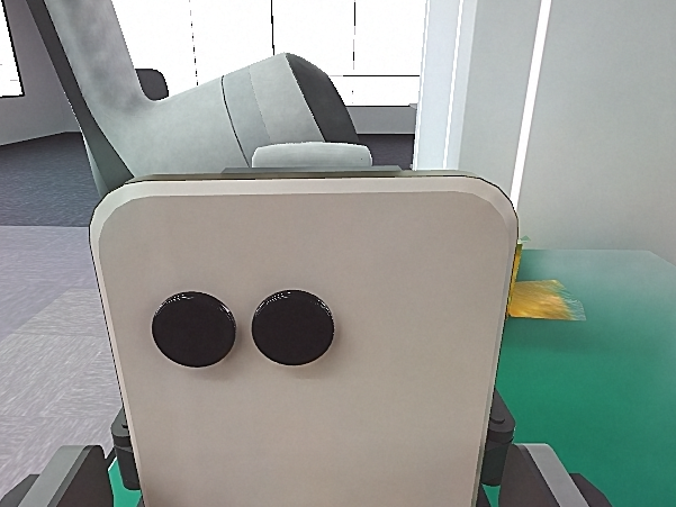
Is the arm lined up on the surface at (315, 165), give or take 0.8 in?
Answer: nope
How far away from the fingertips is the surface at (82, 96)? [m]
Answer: about 0.269 m
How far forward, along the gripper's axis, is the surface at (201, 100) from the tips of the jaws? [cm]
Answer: about 22.7 cm
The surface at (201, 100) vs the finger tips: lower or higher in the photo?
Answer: higher
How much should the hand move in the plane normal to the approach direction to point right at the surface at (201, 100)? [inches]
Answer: left 2.8 in and up 2.6 in
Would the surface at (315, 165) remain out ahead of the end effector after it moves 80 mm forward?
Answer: yep
